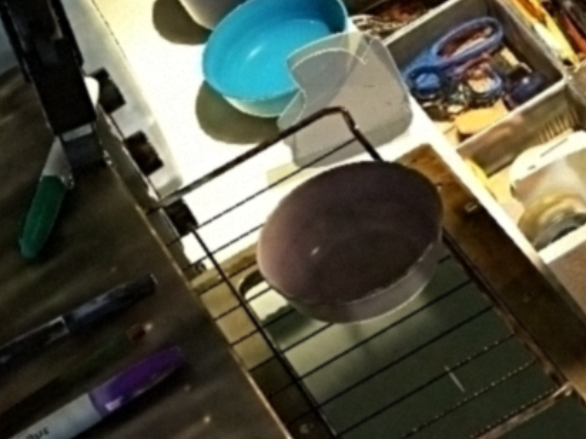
Relative to the camera, the pink bowl at pixel (327, 224) sits at a depth of 1.48 m.
Measured from the camera, the blue scissors at pixel (418, 71) is 2.03 m away.
The range from the camera to the point at (337, 305) is 1.39 m.
Looking through the camera, the point at (245, 344) is about 1.55 m away.
The point at (248, 89) is at a depth of 1.82 m.
